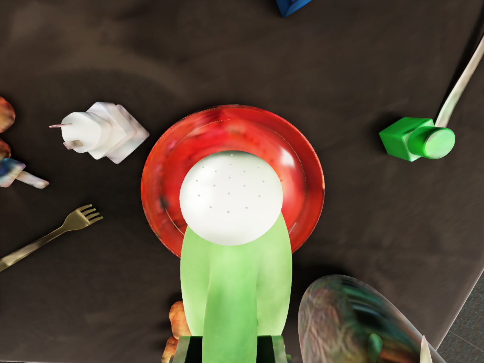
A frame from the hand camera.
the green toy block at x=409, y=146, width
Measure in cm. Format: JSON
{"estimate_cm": 4.1}

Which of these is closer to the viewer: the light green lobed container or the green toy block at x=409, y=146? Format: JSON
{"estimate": "light green lobed container"}

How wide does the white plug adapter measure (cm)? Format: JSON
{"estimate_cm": 6.2}

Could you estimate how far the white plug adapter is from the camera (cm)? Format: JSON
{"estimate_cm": 17.8}

